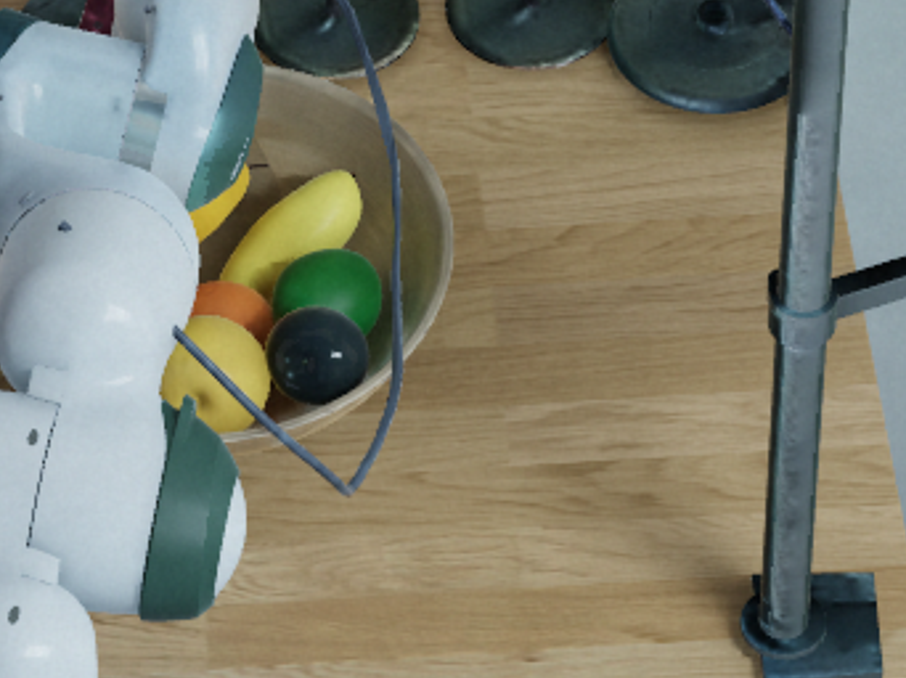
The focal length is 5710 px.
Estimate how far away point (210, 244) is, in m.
3.76
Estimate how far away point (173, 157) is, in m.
3.38
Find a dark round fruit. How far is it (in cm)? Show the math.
Position in the image: (321, 350)
Edge pixels: (264, 354), (368, 354)
Apparent size = 368 − 264 = 104 px
Real size ≈ 6.5 cm
Distance from the camera = focal length × real size ÷ apparent size = 5710 × 6.5 ÷ 104 = 356.9 cm
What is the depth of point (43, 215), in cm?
314.4
